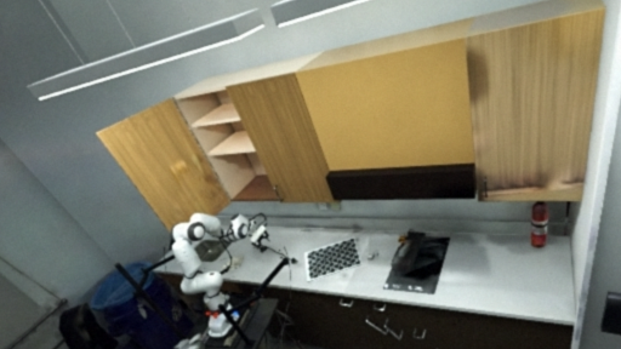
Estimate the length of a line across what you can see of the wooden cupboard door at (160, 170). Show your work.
Actual size ≈ 44.9 cm
Opposite edges: (134, 186), (199, 148)
Apparent size = √((199 - 134)² + (186 - 148)²) = 75 px
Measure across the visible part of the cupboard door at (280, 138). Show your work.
Actual size ≈ 74.6 cm
Opposite edges: (259, 78), (304, 202)
Apparent size = √((304 - 259)² + (202 - 78)²) = 132 px
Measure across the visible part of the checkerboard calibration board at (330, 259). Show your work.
Actual size ≈ 38.2 cm
Opposite edges: (305, 267), (357, 251)
Apparent size = √((357 - 305)² + (267 - 251)²) = 54 px
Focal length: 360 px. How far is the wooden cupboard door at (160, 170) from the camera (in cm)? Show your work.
Depth = focal length × actual size / apparent size = 360 × 44.9 / 75 = 215.5 cm
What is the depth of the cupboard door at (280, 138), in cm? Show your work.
Depth = focal length × actual size / apparent size = 360 × 74.6 / 132 = 203.5 cm
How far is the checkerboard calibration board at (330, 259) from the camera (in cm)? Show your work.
Depth = focal length × actual size / apparent size = 360 × 38.2 / 54 = 254.7 cm
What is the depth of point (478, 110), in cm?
149.1
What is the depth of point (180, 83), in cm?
244.9
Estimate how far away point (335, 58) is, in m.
1.683
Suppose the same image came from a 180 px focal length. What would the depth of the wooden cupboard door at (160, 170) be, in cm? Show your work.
Depth = focal length × actual size / apparent size = 180 × 44.9 / 75 = 107.8 cm
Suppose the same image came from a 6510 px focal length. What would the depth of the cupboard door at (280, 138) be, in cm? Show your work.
Depth = focal length × actual size / apparent size = 6510 × 74.6 / 132 = 3679.1 cm
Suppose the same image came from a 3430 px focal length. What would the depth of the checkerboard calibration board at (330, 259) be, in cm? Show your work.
Depth = focal length × actual size / apparent size = 3430 × 38.2 / 54 = 2426.4 cm
